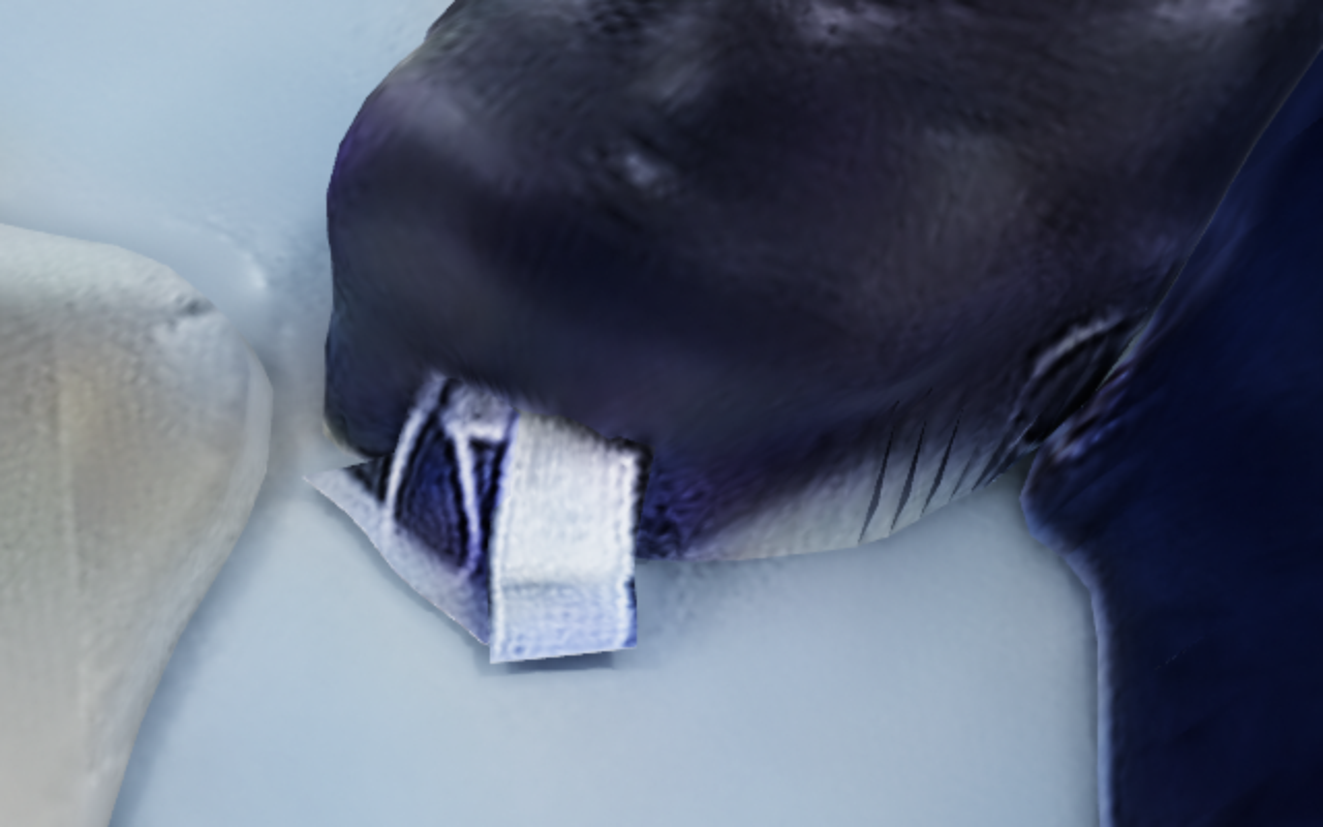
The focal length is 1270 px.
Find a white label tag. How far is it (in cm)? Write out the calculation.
Pixel: (534, 540)
Edges: (450, 615), (520, 409)
Span in the image = √((520 − 450)² + (615 − 409)²) = 218 px
Physical span ≈ 6.4 cm
Distance from the camera = focal length × physical span / span in the image = 1270 × 6.4 / 218 = 37.3 cm
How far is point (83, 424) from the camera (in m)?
0.350
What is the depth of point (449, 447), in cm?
37.5
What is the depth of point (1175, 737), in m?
0.372
